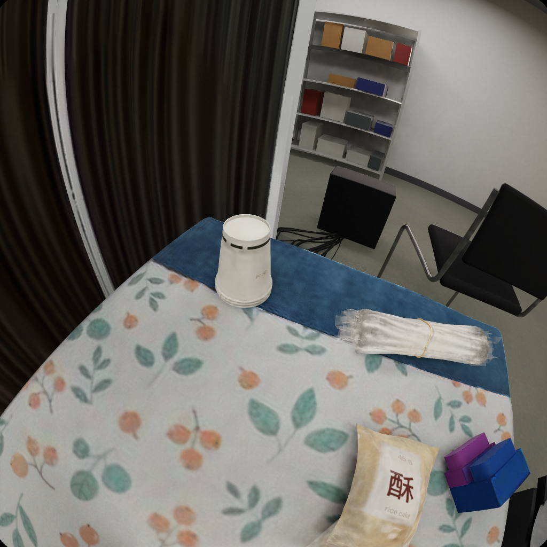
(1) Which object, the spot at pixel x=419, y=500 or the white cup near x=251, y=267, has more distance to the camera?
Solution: The white cup near x=251, y=267 is further away.
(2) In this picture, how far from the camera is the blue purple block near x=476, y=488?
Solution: Depth: 13.6 centimetres.
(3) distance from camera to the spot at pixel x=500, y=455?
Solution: Approximately 14.1 centimetres.
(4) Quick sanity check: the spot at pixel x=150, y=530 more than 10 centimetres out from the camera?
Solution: Yes
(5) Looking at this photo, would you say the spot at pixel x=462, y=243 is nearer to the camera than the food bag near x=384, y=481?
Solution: No
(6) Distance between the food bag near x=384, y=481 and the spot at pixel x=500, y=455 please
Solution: Best guess: 13.1 centimetres.
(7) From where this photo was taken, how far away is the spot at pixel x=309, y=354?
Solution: Estimated at 28.7 centimetres.
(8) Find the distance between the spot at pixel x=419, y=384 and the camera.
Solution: It's roughly 26.7 centimetres from the lens.
